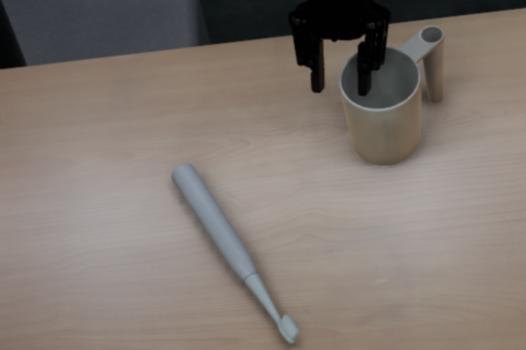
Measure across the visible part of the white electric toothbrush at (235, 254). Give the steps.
Real span ~ 2.3 cm
Edges: (225, 261), (246, 247)
Span in pixels = sqrt((246 - 225)**2 + (261 - 247)**2) = 25 px
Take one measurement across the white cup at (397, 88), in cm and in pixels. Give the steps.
Real span ~ 10.7 cm
Edges: (388, 47), (413, 153)
Span in pixels = sqrt((413 - 388)**2 + (153 - 47)**2) = 109 px
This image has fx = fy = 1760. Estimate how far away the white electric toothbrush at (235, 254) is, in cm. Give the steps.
Depth = focal length * real span / span in pixels = 1760 * 2.3 / 25 = 161.9 cm
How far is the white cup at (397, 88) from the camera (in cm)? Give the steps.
Depth = focal length * real span / span in pixels = 1760 * 10.7 / 109 = 172.8 cm
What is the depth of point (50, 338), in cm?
161.2
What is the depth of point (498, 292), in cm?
158.4
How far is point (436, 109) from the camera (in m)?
1.706
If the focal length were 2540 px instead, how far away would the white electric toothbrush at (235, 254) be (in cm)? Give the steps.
Depth = focal length * real span / span in pixels = 2540 * 2.3 / 25 = 233.7 cm
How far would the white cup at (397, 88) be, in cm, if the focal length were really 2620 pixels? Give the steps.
Depth = focal length * real span / span in pixels = 2620 * 10.7 / 109 = 257.2 cm
